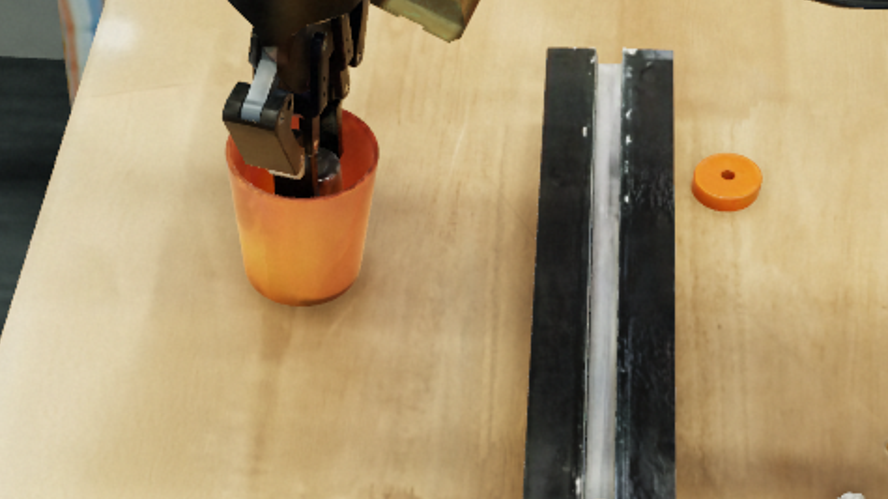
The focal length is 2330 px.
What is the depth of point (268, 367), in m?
1.175
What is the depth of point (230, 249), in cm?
123.6
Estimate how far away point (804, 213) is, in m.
1.236
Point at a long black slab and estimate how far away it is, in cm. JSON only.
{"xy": [586, 378], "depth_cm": 108.9}
